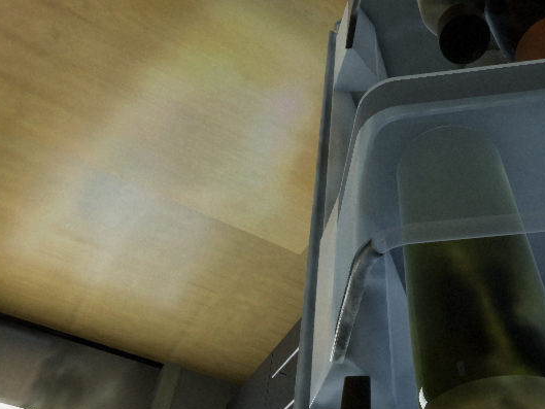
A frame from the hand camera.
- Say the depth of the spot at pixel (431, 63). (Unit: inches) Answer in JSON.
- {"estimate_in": 19.9}
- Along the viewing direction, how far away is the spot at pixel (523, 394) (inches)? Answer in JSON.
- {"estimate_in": 5.2}
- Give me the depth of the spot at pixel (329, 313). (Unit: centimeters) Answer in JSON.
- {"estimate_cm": 22.9}
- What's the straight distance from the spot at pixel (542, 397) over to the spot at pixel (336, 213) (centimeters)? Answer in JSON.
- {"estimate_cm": 15.1}
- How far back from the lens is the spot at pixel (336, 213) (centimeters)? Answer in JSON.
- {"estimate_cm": 27.0}
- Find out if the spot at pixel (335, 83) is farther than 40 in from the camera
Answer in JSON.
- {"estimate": false}
